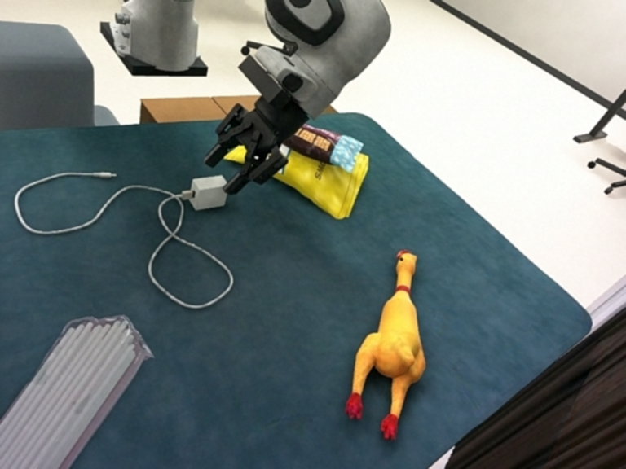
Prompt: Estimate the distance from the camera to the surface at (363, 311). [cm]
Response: 64.6 centimetres

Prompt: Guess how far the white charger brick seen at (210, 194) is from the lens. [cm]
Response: 67.8 centimetres

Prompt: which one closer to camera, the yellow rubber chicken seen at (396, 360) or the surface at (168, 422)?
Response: the surface at (168, 422)

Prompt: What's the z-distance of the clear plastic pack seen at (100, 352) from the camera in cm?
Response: 45.5 centimetres

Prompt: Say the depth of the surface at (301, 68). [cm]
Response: 61.2 centimetres

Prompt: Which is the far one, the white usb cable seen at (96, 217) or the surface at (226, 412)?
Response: the white usb cable seen at (96, 217)

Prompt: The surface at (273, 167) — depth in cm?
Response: 65.3 centimetres

